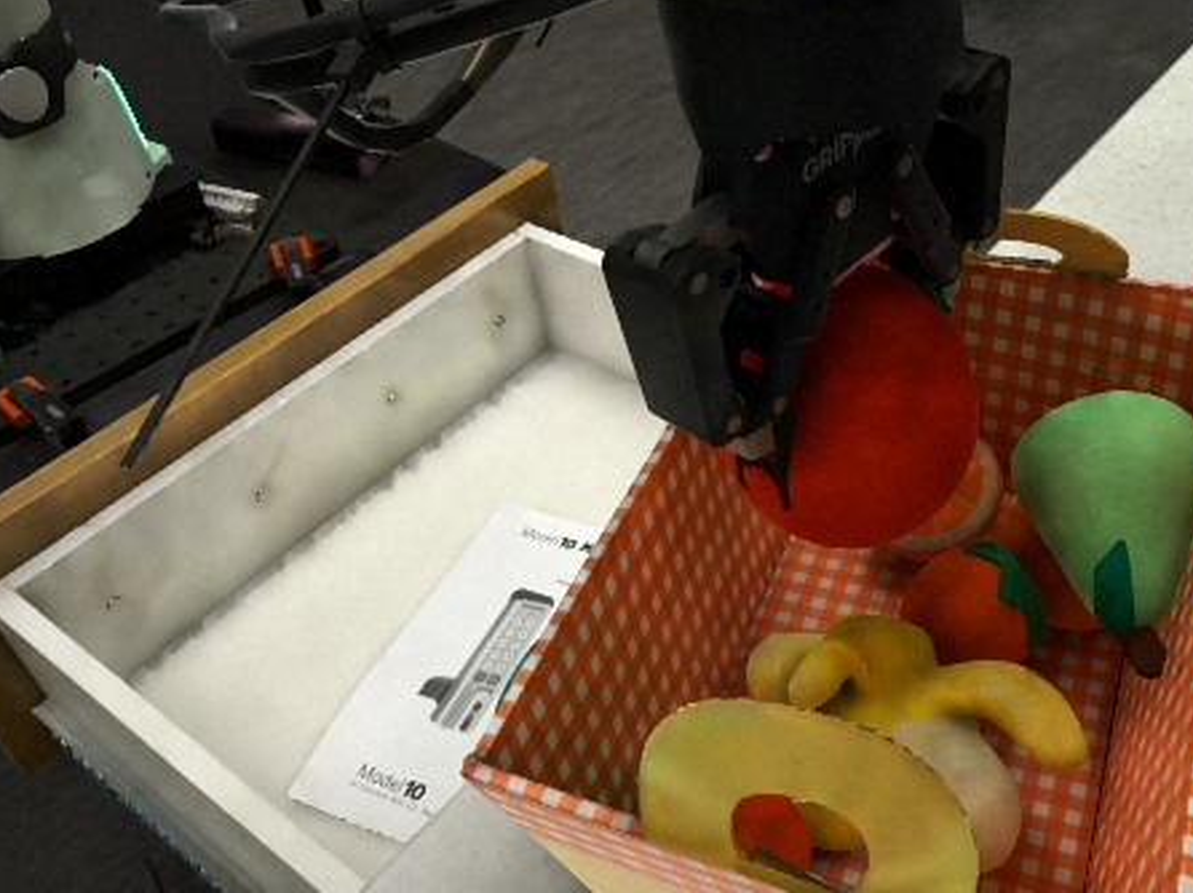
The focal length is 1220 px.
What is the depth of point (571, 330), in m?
0.85
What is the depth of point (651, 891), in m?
0.34
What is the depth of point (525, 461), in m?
0.79
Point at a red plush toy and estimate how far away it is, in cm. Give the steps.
Pixel: (908, 447)
Endpoints: (794, 534), (950, 307)
Size in pixels = √((950 − 794)² + (534 − 307)²) = 275 px
Physical size ≈ 8.5 cm
Depth = focal length × physical size / size in pixels = 1220 × 8.5 / 275 = 37.7 cm
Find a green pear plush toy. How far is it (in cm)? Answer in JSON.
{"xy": [1095, 522], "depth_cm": 38.7}
